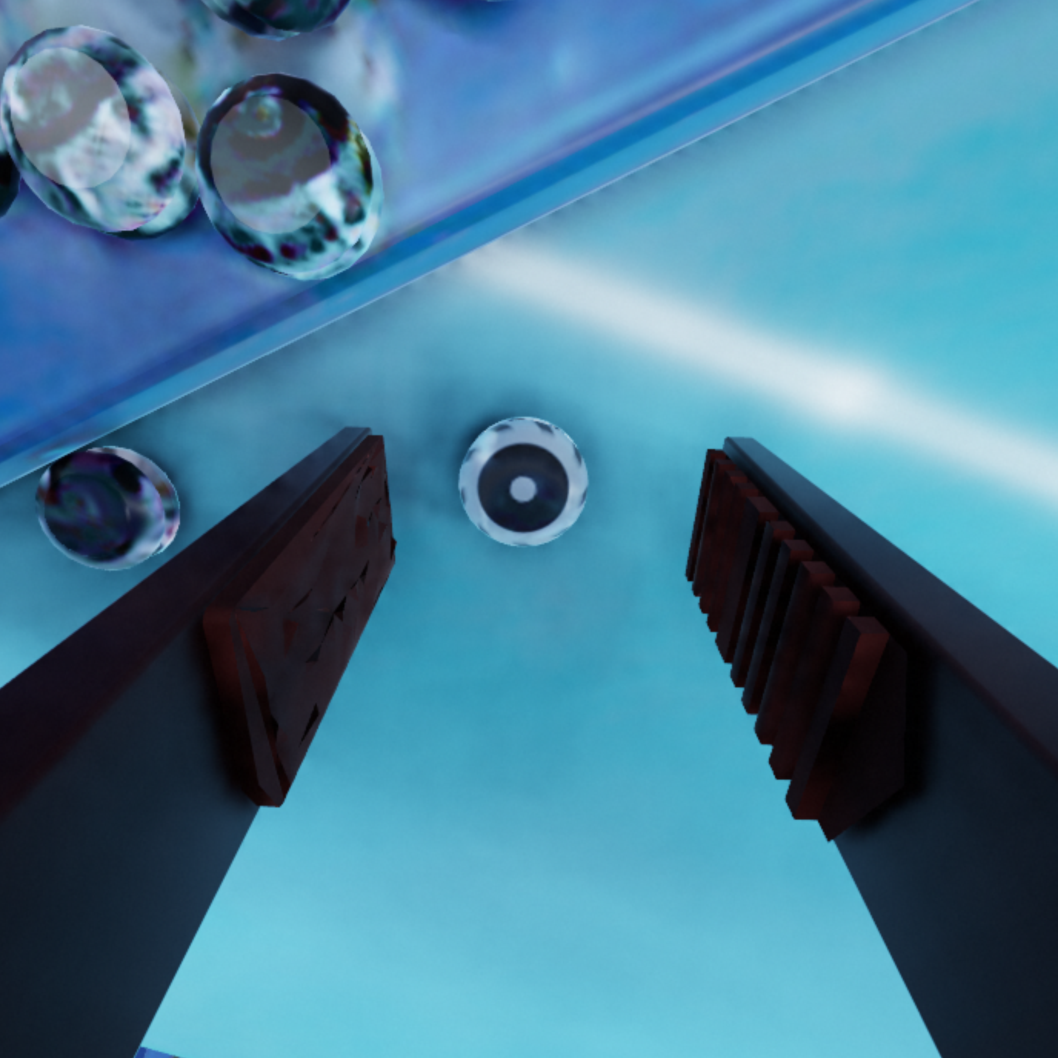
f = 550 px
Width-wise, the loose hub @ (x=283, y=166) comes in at 2 centimetres.
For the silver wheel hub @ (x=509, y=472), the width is 2 centimetres.
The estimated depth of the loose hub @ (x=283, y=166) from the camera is 7 centimetres.
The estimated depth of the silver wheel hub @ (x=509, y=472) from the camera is 9 centimetres.
